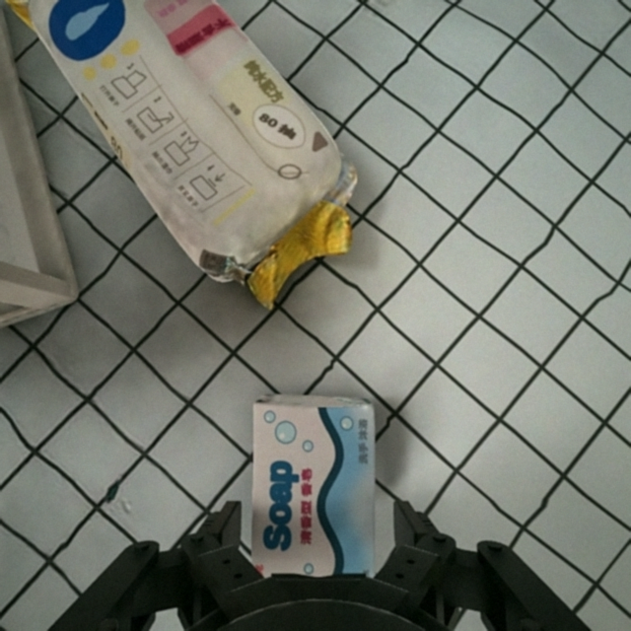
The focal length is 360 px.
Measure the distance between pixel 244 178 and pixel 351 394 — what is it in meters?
0.132

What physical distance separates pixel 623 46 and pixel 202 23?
0.269m

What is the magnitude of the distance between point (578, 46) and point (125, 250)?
0.324 metres

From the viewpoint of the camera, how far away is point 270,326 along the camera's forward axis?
21.5cm

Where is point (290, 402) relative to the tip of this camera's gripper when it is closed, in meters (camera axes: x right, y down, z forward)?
(-0.014, -0.058, 0.002)

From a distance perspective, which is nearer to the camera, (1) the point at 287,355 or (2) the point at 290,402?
(2) the point at 290,402

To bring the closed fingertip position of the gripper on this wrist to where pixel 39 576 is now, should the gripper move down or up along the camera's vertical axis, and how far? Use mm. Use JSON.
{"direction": "down", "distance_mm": 43}

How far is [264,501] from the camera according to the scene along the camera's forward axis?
0.565ft

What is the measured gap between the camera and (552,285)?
219 millimetres

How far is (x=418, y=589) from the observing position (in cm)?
10.0

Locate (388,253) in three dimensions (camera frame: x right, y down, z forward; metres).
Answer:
(0.046, -0.038, 0.221)

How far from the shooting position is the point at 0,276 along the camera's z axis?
0.536 ft

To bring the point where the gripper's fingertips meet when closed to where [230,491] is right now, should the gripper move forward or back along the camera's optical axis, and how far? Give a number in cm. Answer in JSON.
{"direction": "forward", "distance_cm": 2.4}

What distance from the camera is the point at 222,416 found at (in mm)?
209

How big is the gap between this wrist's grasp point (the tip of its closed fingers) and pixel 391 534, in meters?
0.052

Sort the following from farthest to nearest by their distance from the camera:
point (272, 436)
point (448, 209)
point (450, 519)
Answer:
point (448, 209), point (450, 519), point (272, 436)

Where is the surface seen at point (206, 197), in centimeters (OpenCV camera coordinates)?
(-5.2, -5.6, 17.0)

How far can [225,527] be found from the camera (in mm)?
147

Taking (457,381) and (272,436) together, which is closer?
(272,436)

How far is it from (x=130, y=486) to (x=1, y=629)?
9.7 cm

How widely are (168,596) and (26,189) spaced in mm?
236

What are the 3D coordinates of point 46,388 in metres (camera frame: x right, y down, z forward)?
(-0.157, 0.043, 0.209)

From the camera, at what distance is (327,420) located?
0.176 meters

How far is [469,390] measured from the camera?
212mm

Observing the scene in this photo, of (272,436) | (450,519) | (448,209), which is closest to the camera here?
(272,436)

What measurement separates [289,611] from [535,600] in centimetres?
8.4
